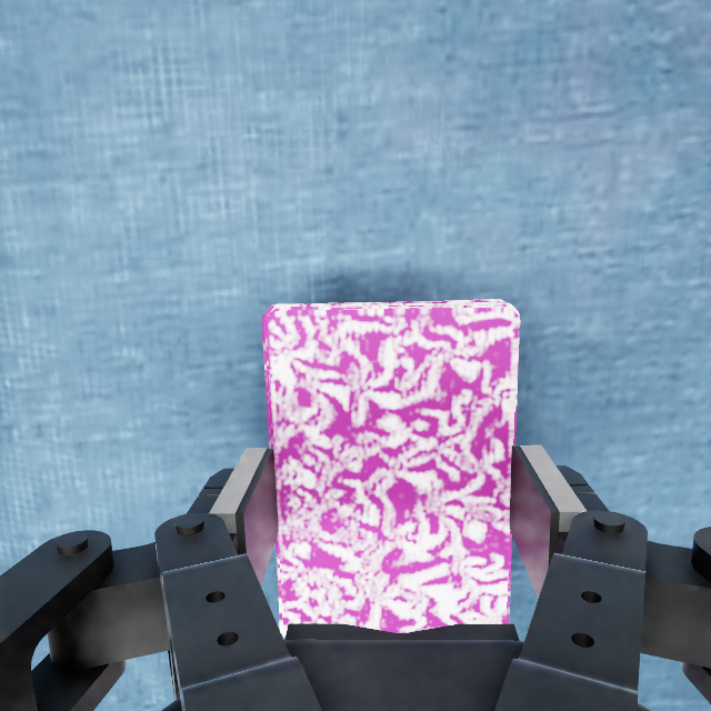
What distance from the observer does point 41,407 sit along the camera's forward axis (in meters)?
0.18

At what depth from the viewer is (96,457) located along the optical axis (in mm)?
184

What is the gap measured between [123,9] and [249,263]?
69mm

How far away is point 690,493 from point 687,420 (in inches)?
0.88

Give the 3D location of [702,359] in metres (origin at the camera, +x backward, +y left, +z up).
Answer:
(-0.171, -0.095, -0.001)

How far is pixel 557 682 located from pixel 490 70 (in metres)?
0.14

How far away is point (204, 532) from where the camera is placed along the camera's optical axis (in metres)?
0.11

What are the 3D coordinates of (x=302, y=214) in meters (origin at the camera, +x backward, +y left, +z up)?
(-0.166, 0.014, 0.037)

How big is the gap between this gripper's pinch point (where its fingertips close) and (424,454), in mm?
11

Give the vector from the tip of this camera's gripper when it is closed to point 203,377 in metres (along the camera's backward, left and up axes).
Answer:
(-0.025, 0.052, 0.026)

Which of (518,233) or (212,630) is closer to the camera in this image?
(212,630)

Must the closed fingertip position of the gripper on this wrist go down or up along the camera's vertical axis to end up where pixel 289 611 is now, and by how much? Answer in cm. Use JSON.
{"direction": "down", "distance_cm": 3.3}

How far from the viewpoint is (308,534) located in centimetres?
15.6

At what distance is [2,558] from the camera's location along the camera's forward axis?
0.632ft

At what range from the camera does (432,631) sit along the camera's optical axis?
0.09 m

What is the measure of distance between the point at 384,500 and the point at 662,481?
0.09 metres

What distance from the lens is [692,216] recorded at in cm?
16.3

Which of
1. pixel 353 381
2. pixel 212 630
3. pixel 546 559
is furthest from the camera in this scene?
pixel 353 381

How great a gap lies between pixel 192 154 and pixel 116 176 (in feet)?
0.07

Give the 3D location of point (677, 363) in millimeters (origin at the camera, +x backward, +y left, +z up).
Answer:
(-172, -88, -2)

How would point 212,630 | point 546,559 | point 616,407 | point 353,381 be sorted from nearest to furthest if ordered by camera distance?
1. point 212,630
2. point 546,559
3. point 353,381
4. point 616,407

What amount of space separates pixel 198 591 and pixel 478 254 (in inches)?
4.53

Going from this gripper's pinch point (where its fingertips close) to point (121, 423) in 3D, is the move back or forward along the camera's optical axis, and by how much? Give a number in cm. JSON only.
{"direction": "forward", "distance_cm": 2.9}

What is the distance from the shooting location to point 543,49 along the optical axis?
0.15 m

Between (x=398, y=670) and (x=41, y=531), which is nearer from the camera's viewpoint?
(x=398, y=670)

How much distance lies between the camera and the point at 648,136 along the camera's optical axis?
0.16 m
